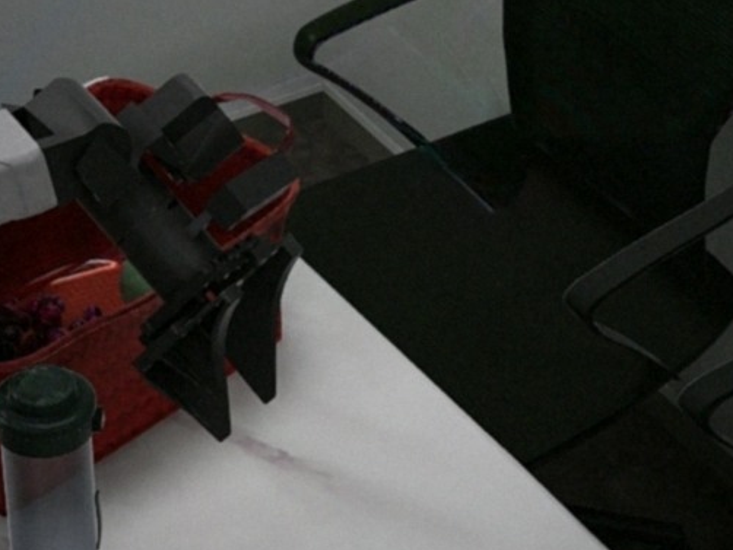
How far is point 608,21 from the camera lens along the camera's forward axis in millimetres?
2755

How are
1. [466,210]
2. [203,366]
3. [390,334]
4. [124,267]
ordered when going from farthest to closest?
[466,210] > [390,334] > [124,267] > [203,366]

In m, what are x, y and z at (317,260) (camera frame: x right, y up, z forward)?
(-0.055, 0.016, 2.854)

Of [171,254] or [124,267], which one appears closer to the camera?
[171,254]

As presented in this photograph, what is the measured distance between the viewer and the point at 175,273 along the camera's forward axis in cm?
181.6

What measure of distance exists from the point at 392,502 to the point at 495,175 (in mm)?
940

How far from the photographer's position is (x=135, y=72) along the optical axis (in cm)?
361.3

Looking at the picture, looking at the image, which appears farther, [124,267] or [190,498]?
[124,267]

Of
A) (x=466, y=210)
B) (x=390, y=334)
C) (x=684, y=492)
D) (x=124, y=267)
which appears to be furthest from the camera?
(x=684, y=492)

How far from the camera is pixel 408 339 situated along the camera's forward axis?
2.743 metres

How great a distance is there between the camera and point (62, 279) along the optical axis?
2.338 m

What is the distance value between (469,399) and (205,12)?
1.134 metres

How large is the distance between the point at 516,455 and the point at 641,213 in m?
0.370

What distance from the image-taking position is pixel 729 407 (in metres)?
3.167

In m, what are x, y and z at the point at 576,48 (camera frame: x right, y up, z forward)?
(0.230, 0.248, 2.781)

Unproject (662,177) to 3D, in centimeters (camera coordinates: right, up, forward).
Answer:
(31.7, 10.5, 272.1)

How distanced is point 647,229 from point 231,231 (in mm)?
717

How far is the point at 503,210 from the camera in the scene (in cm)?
293.3

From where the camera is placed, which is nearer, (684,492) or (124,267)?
(124,267)

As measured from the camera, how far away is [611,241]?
289.3 centimetres

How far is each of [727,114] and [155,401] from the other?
29.40 inches

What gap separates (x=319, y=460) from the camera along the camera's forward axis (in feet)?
7.061

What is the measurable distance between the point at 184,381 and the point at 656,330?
104.6cm
